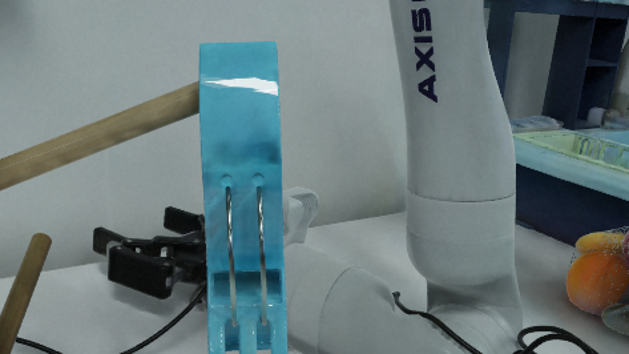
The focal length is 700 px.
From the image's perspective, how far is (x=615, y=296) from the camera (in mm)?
664

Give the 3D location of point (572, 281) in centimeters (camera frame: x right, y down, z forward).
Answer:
(24.3, 9.9, 68.8)

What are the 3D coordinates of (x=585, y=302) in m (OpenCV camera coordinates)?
(0.251, 0.116, 0.676)

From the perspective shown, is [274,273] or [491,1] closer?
[274,273]

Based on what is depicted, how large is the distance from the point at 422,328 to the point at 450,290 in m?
0.05

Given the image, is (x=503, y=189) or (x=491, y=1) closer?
(x=503, y=189)

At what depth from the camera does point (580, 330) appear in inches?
25.39

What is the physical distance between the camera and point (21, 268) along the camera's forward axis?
280 mm

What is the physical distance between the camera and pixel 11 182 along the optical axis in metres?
0.20

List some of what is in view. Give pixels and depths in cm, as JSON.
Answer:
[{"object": "blue slotted strip", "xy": [259, 305], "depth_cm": 20.0}, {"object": "pale green container", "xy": [561, 143], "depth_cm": 95.3}]

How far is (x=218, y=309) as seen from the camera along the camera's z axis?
0.20 m

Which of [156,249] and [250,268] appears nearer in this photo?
[250,268]

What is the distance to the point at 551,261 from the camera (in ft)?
2.62

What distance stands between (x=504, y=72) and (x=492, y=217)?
1.562 ft

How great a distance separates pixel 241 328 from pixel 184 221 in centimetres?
48.2

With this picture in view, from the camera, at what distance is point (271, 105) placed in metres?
0.19

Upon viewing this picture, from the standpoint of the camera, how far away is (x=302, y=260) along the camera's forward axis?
53.8 centimetres

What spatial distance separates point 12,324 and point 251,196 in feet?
0.42
